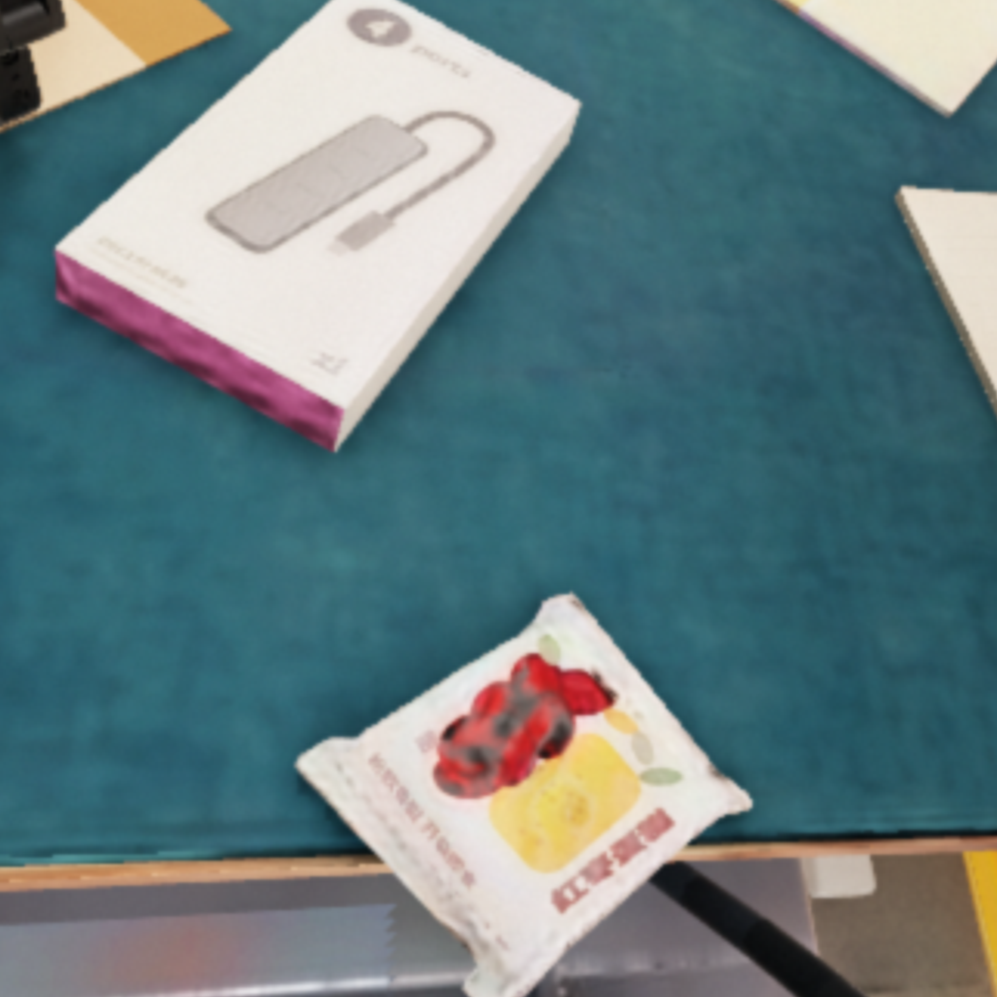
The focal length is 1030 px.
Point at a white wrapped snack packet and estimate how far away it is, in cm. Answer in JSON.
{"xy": [531, 747], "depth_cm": 29.8}
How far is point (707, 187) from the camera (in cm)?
46.7
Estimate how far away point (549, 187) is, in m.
0.442
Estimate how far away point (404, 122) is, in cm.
40.6
